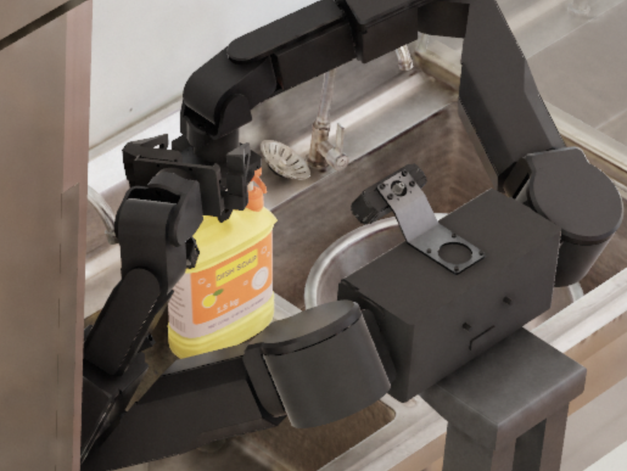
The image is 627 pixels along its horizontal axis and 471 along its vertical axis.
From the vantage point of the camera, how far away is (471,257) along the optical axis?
3.940 m

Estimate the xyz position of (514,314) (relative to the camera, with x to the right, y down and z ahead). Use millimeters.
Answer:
(233, 92, 4002)

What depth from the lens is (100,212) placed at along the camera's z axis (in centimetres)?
419.8

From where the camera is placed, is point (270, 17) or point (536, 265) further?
point (270, 17)

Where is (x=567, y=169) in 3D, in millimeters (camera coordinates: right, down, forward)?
(301, -78, 4074)

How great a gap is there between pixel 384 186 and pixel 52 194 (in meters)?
0.536

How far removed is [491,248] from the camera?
395.4 centimetres

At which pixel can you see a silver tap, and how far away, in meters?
[314,156], 4.719 meters

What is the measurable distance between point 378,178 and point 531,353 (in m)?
0.864

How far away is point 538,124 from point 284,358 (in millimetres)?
504

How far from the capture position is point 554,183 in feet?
13.304

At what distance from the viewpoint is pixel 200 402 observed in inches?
153.56

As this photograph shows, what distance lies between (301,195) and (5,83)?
1337 mm

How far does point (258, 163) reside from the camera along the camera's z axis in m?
4.224

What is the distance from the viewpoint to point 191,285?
4.295 metres

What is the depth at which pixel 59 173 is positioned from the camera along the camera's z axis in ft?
11.596

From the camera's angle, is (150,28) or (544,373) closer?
(544,373)

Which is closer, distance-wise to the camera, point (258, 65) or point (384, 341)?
point (384, 341)
